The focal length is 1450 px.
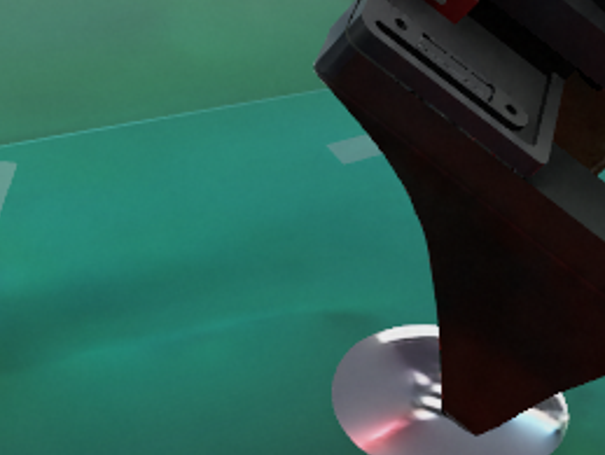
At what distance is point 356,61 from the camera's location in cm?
30.4

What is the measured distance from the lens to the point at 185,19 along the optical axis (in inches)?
34.26

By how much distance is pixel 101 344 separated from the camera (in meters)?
0.624

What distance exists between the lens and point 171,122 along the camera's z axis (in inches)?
30.45

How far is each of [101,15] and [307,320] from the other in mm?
311

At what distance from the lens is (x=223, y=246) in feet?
2.249

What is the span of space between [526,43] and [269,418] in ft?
0.948

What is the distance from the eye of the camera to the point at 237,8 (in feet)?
2.901

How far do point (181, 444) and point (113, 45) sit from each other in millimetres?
334

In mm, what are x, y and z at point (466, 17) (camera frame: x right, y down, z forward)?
(37, -48, 335)

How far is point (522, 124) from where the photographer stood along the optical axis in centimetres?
31.4

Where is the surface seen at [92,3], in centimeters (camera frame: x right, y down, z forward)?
(-12.9, -13.9, 88.4)

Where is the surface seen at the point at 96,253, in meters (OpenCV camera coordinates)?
(-0.097, 0.012, 0.677)

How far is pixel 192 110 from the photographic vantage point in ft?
2.575

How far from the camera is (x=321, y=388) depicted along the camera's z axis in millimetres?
608

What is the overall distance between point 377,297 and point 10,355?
166 mm
